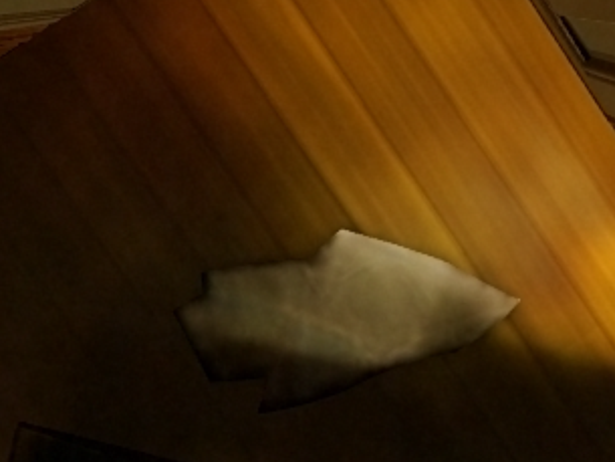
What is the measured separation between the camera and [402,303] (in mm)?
1324

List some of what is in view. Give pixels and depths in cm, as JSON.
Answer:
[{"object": "paper", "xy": [339, 311], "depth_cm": 132.6}]

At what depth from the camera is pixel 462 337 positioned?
1.33 metres

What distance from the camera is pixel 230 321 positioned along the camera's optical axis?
1.33 m

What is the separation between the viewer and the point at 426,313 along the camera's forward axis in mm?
1324

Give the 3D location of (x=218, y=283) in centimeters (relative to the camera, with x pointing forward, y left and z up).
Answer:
(132.3, 6.8, -4.0)

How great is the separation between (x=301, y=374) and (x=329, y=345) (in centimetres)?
3.1

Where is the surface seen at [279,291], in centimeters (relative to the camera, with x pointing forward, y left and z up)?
(132.2, 2.2, -4.7)

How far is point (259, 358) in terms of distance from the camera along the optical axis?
133.2 centimetres

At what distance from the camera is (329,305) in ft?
4.35

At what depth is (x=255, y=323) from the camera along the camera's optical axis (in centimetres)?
132.7

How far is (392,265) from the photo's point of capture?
1320mm

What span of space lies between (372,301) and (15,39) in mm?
369
